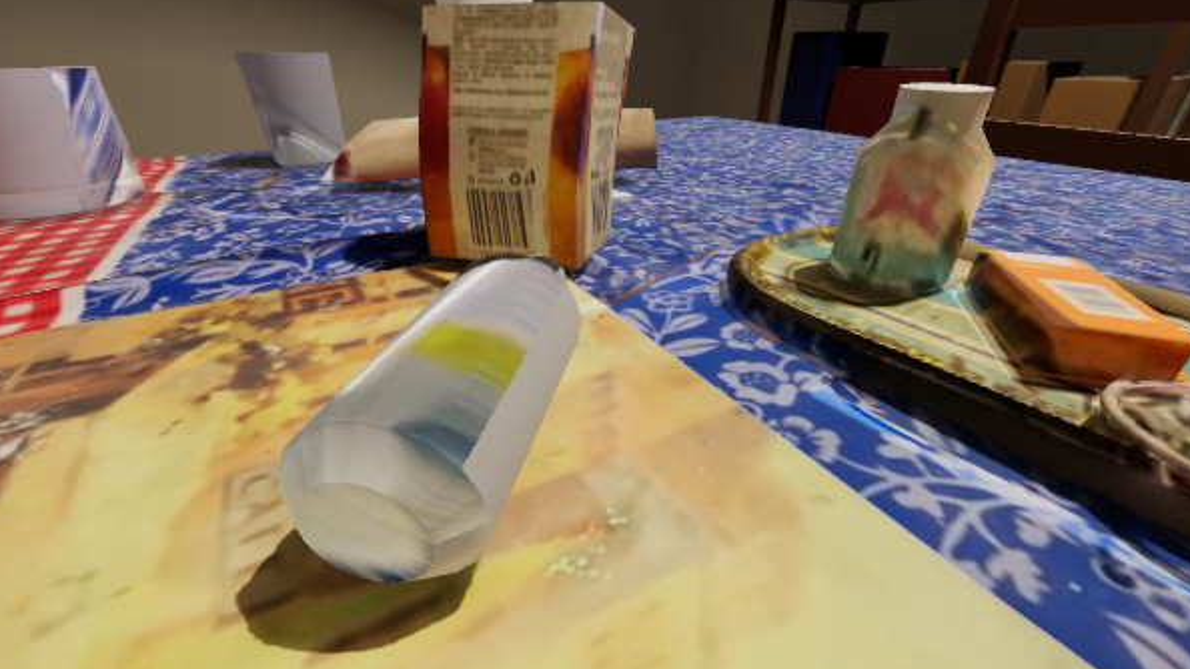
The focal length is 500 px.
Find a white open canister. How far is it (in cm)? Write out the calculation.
Pixel: (15, 147)
Edge pixels: (23, 68), (29, 219)
Size in the image = √((29 − 23)² + (219 − 68)²) = 151 px
Real size ≈ 8.6 cm
Distance from the camera = focal length × real size / size in the image = 500 × 8.6 / 151 = 28.5 cm
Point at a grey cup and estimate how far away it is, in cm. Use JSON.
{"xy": [277, 85], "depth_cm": 41.6}
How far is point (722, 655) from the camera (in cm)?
8.3
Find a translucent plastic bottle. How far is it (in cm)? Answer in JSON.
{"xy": [463, 407], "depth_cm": 8.5}
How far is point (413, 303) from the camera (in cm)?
20.0
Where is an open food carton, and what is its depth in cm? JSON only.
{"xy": [541, 143], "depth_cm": 20.2}
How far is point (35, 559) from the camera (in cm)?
9.9
